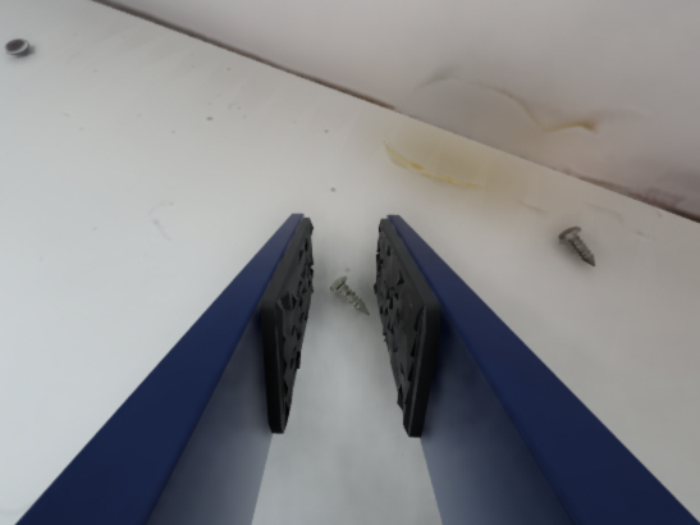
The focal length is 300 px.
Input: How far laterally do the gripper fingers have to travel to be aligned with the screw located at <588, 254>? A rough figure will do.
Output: 3 in to the right
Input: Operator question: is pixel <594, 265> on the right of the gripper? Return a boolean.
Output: true
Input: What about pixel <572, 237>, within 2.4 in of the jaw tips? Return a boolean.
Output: false
